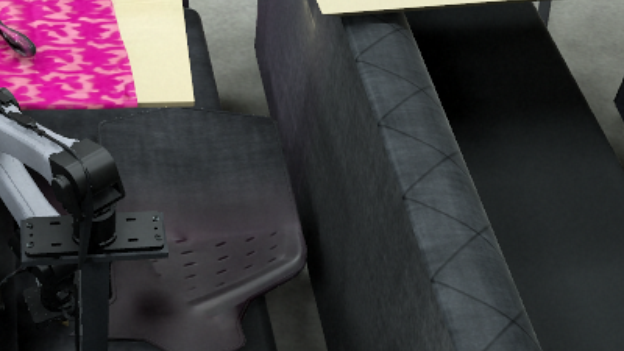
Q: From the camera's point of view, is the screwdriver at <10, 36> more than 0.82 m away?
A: yes
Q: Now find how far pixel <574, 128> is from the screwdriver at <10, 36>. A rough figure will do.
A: around 1.3 m
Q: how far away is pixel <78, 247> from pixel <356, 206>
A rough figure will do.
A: around 0.6 m
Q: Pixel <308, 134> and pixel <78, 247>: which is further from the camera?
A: pixel <308, 134>
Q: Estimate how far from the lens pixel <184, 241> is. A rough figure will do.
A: around 2.1 m
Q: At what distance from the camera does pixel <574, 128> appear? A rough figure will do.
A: around 2.5 m
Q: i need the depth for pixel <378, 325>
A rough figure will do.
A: around 1.9 m
